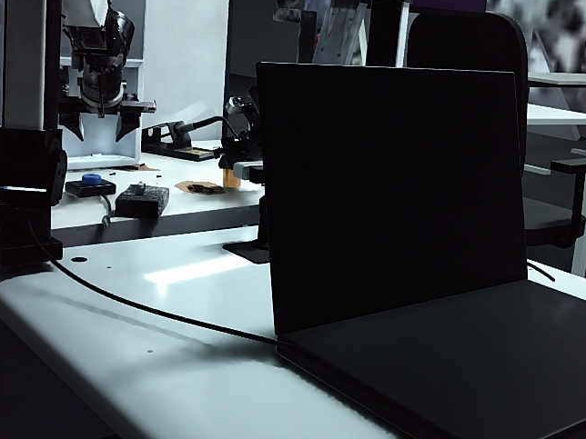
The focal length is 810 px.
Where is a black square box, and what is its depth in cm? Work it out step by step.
Position in the image: (70, 187)
Endpoints: (64, 190), (116, 186)
Size in pixels = sqrt((116 - 64)^2 + (190 - 186)^2) = 52 px
True size ≈ 8.5 cm
Distance from the camera = focal length * true size / size in pixels = 810 * 8.5 / 52 = 132.4 cm
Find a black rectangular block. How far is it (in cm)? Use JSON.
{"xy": [147, 204], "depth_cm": 124.3}
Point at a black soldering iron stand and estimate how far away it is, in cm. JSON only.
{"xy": [183, 143], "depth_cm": 179.0}
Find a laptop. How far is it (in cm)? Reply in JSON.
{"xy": [423, 353], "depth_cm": 73.2}
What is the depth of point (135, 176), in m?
1.542
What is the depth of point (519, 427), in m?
0.608
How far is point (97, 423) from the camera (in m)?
1.976
